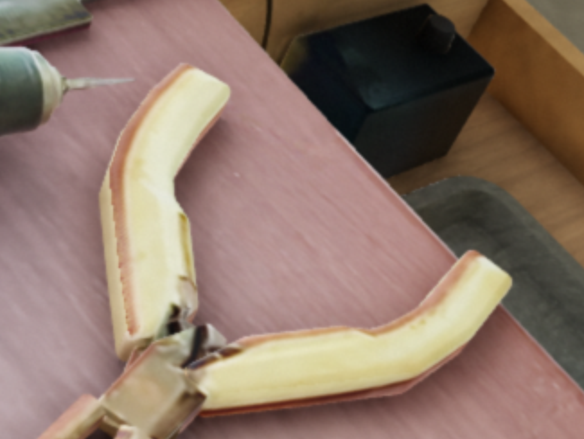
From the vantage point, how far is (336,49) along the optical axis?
527mm

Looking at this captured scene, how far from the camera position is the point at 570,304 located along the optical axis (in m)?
0.54

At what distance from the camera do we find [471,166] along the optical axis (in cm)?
59.8

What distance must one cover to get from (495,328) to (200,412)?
78 mm

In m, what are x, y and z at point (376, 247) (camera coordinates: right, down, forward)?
(0.019, 0.006, 0.279)

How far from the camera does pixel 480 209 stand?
56.2cm

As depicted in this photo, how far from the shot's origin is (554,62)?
613 millimetres

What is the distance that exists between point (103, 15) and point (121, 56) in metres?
0.01

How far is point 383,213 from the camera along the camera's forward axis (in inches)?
11.33

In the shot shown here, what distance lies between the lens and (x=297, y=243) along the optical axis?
0.888 feet

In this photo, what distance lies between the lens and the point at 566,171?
62.3 centimetres

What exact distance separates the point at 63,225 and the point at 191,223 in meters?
0.03

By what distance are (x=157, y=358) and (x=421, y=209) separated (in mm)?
323

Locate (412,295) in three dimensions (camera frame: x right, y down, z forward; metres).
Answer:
(0.026, 0.017, 0.272)

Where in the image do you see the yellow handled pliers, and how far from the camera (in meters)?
[300,369], 0.233 meters
